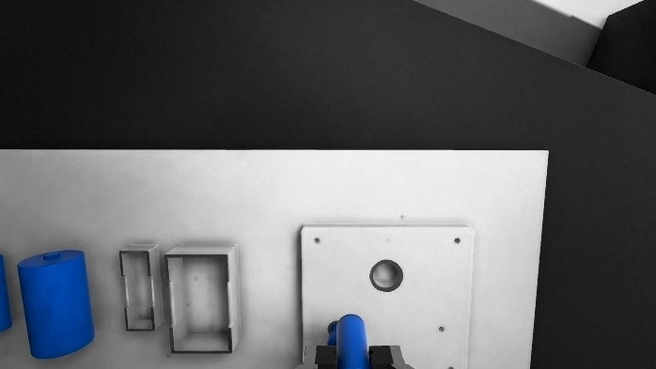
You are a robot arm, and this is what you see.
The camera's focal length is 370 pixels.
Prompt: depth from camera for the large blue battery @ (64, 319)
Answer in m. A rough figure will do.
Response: 0.23

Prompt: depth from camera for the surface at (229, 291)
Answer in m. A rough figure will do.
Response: 0.23

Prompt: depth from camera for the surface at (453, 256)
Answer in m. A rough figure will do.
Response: 0.24

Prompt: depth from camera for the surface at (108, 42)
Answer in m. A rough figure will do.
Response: 0.24

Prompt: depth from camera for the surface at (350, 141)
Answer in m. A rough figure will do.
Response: 0.24

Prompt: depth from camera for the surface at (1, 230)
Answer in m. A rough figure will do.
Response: 0.25

